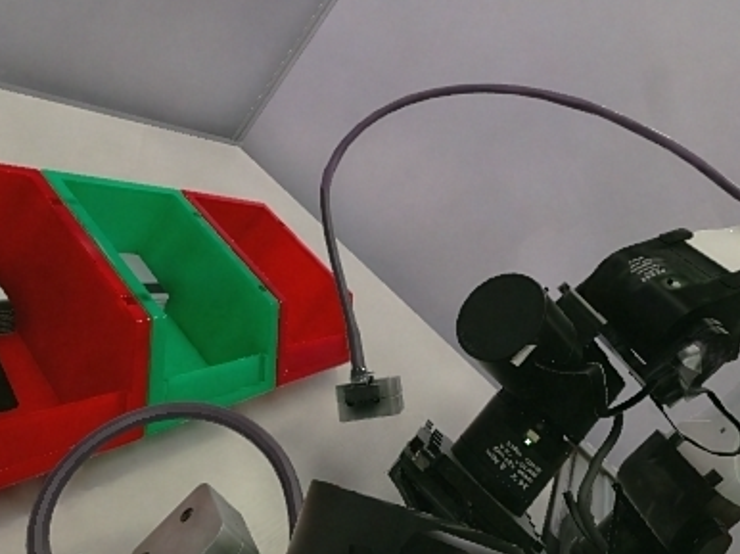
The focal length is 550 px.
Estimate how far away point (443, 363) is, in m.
0.75
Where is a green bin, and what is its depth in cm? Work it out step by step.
Location: (223, 309)
Edge pixels: (134, 182), (234, 404)
Apparent size = sqrt((234 - 134)^2 + (404 - 182)^2) = 243 px
Actual size ≈ 18.5 cm
Depth = focal length * actual size / apparent size = 550 * 18.5 / 243 = 41.9 cm
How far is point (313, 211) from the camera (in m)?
1.00
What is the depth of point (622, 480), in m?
0.49
